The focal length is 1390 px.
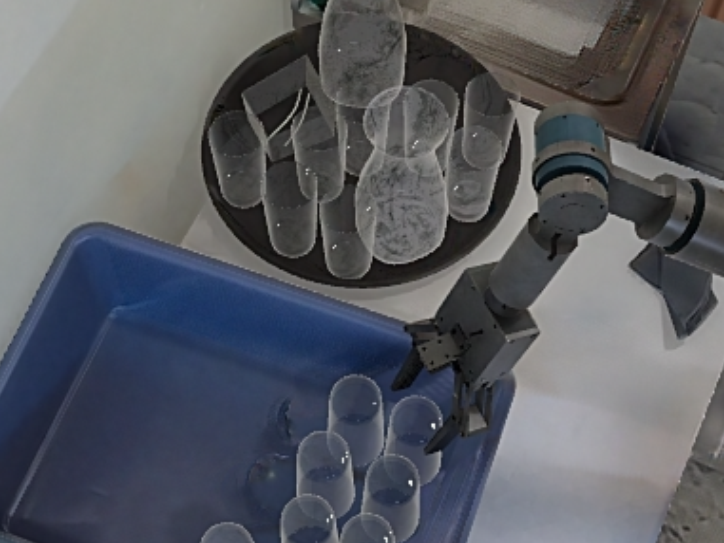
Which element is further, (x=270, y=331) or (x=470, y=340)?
(x=270, y=331)

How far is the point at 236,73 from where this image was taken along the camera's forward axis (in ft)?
5.72

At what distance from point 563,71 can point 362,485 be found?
88.8cm

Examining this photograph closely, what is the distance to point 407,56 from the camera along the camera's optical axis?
1778 millimetres

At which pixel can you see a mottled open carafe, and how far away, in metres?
(403, 198), 1.523 metres

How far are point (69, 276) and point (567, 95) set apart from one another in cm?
71.7

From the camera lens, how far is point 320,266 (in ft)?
5.36

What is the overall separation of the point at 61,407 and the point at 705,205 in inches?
29.61

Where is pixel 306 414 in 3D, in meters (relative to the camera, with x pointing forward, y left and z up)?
(1.547, 0.061, -0.160)

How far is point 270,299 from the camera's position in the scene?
1485mm

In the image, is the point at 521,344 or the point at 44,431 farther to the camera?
the point at 44,431

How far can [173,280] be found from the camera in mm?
1523

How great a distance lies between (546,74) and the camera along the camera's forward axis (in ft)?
7.02

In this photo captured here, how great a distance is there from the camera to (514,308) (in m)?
1.24

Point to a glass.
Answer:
[464, 185]

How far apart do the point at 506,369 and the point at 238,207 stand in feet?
1.64

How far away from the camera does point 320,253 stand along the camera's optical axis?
1.64 metres

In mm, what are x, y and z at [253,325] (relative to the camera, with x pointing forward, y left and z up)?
(1533, 119, -60)

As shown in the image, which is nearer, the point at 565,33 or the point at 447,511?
the point at 447,511
